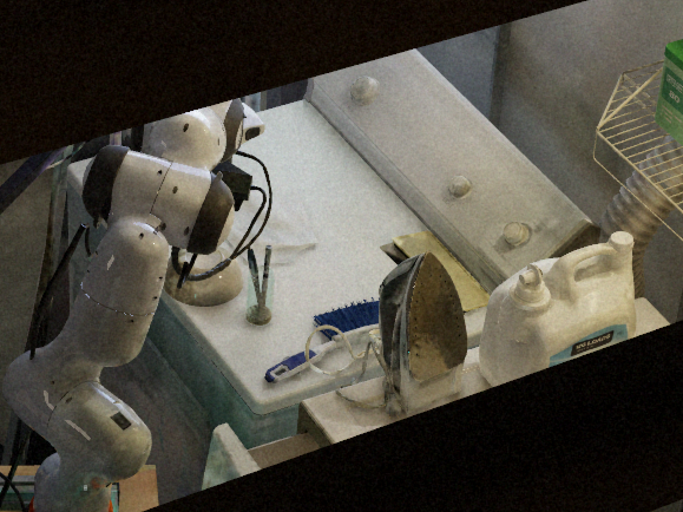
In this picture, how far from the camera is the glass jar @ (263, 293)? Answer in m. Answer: In camera coordinates, the glass jar @ (263, 293) has a depth of 4.26 metres.
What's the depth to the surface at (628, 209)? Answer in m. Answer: The estimated depth of the surface at (628, 209) from the camera is 4.37 metres.
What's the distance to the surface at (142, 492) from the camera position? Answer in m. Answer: From where the picture was taken, the surface at (142, 492) is about 4.13 metres away.
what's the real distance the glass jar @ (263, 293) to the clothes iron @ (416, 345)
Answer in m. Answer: Taking depth into account, the glass jar @ (263, 293) and the clothes iron @ (416, 345) are 0.38 metres apart.
